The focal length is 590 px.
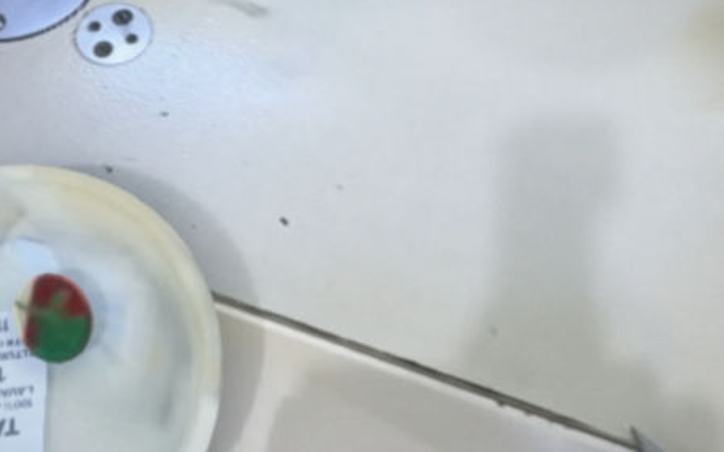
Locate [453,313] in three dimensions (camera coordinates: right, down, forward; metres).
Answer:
(0.025, 0.025, 0.165)

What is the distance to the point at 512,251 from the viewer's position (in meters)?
0.175

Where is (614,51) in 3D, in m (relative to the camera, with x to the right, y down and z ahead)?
(0.082, -0.057, 0.208)

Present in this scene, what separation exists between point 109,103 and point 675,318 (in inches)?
7.03

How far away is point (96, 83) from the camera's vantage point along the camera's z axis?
0.606 ft

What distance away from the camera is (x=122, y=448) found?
139mm

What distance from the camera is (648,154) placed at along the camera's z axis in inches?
7.58

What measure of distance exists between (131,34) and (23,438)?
0.423ft

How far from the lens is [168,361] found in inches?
5.86

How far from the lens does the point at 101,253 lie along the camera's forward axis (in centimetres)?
15.9

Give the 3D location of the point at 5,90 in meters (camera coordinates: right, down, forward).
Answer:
(-0.113, -0.043, 0.181)

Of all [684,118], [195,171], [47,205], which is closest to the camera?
[47,205]

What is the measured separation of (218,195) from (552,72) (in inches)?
4.53

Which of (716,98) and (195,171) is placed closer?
(195,171)

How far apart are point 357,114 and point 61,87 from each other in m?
0.094

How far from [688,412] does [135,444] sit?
144 mm

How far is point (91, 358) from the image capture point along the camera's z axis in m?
0.147

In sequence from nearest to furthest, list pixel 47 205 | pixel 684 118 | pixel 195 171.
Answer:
1. pixel 47 205
2. pixel 195 171
3. pixel 684 118

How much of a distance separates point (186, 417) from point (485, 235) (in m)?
0.098

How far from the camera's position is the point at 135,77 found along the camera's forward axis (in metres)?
0.187

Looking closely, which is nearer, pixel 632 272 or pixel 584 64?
pixel 632 272

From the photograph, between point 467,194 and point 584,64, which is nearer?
point 467,194

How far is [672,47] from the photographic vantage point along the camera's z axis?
8.30 inches
